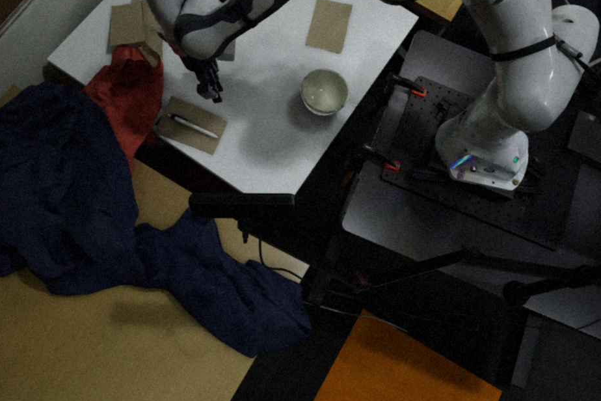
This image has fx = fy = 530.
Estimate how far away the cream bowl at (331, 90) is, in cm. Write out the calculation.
Actual span ≈ 13.2 cm
Opposite edges: (302, 98), (347, 84)
Apparent span = √((347 − 302)² + (98 − 84)²) = 47 px
Distance from the camera = focal length × actual span / apparent span = 530 × 13.2 / 47 = 148.9 cm
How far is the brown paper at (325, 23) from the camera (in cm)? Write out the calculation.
Actual span ≈ 10.6 cm
Opposite edges: (311, 20), (347, 29)
Apparent span = √((347 − 311)² + (29 − 20)²) = 37 px
Distance from the camera = focal length × actual span / apparent span = 530 × 10.6 / 37 = 151.8 cm
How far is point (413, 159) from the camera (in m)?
1.284
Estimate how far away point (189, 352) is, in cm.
125.9
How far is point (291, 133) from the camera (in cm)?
143.8
